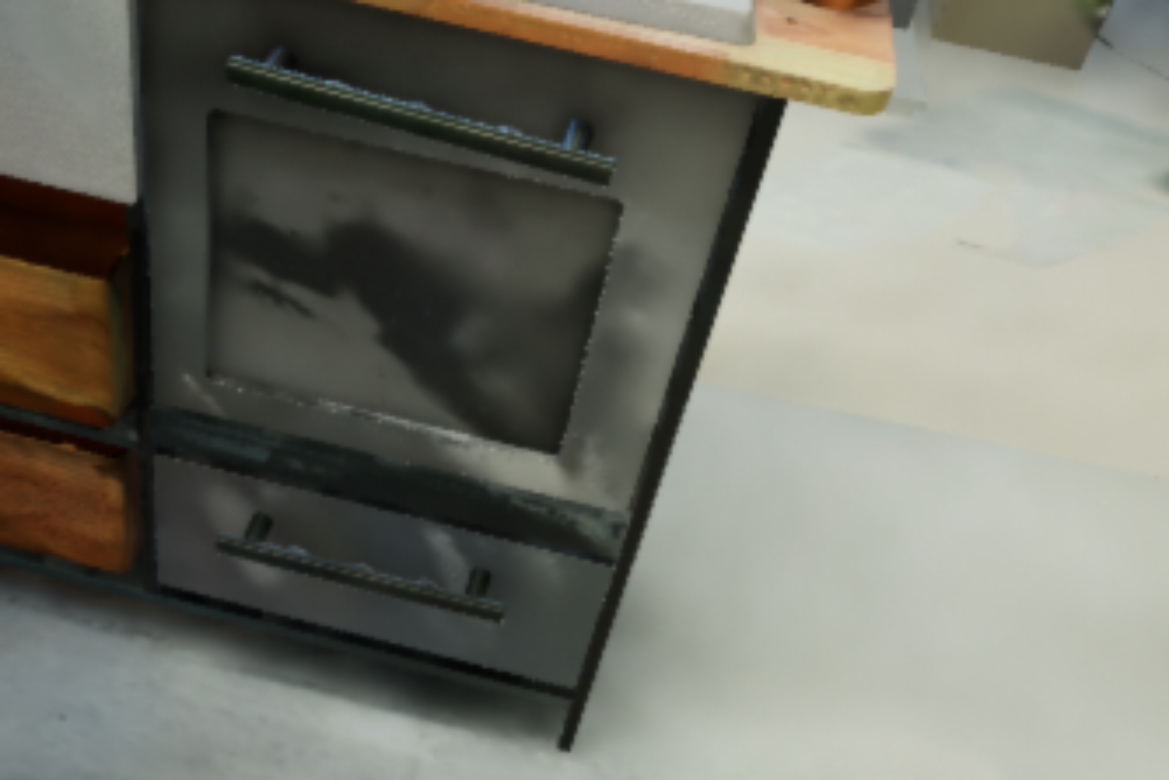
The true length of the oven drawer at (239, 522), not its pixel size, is thirty-three centimetres.
